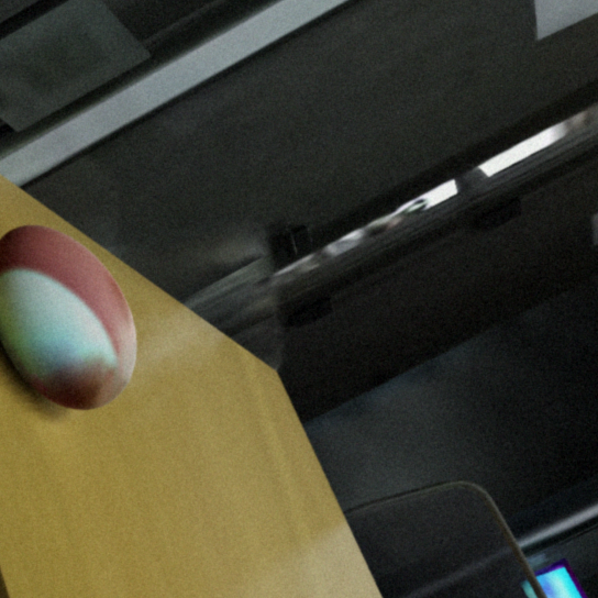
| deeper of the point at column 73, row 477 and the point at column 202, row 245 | the point at column 202, row 245 |
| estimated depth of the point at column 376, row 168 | 2.34 m |
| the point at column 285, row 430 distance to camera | 1.22 m |
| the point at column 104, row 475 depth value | 0.60 m |
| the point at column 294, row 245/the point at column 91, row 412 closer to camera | the point at column 91, row 412 |
